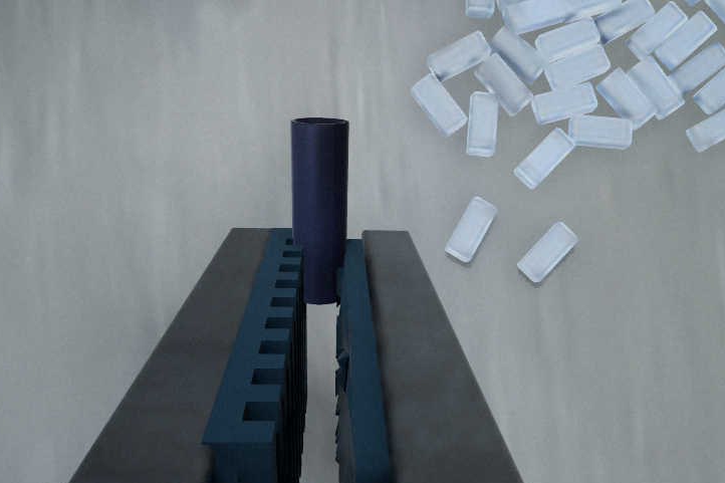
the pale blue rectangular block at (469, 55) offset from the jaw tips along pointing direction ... 62 millimeters.
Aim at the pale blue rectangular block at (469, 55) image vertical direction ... Up.
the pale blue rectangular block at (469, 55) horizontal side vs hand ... Right.
